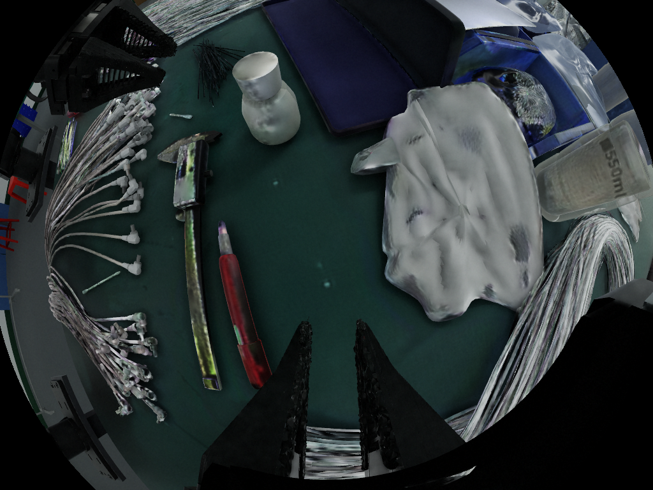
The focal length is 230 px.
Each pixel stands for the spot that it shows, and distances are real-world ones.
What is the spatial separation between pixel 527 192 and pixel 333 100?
18.0 centimetres

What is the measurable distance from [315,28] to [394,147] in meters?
0.214

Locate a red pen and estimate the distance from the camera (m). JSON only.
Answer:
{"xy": [231, 271], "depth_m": 0.160}

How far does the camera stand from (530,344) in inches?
5.06

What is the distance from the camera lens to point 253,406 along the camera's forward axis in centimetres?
5.4

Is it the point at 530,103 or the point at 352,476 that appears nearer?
the point at 352,476

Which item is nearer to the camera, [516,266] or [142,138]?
[516,266]

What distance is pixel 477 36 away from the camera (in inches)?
4.66

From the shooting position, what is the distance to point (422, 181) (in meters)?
0.152

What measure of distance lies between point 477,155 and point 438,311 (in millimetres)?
116

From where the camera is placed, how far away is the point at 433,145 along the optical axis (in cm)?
14.6

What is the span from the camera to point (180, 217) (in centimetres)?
17.2

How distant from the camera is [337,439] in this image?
0.452ft

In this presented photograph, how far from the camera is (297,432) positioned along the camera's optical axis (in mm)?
77

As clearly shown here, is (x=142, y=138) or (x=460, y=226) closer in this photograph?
(x=460, y=226)

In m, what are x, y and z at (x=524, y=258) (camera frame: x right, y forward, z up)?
(0.167, 0.145, -0.011)

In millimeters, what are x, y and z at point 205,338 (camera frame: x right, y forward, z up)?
(-99, 161, -76)

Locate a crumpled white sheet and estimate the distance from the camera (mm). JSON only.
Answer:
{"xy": [430, 227], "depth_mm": 148}

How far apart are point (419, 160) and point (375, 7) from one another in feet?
0.632
